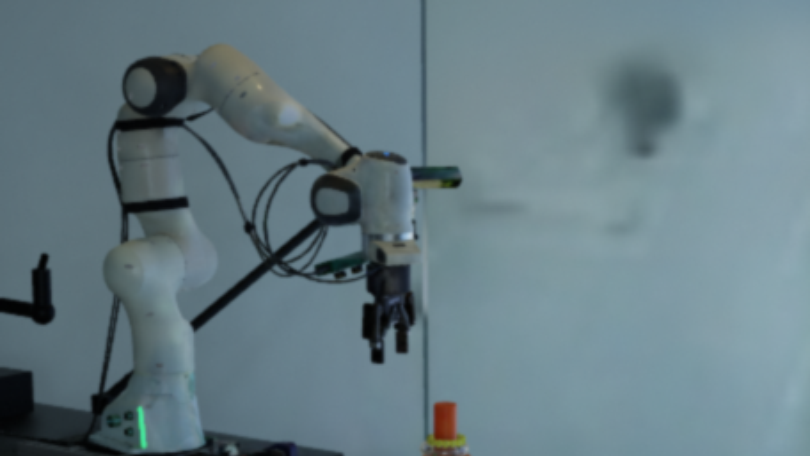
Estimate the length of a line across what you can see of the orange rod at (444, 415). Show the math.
Physical size ≈ 6.5 cm
Edge pixels: (444, 401), (444, 440)
Apparent size = 440 - 401 = 39 px
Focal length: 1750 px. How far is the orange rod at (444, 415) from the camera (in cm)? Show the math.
Depth = focal length · physical size / apparent size = 1750 · 6.5 / 39 = 291.7 cm
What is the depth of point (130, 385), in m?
3.20
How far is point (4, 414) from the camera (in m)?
3.69
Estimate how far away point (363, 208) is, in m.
2.91
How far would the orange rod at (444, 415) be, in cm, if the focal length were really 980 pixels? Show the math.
Depth = focal length · physical size / apparent size = 980 · 6.5 / 39 = 163.3 cm
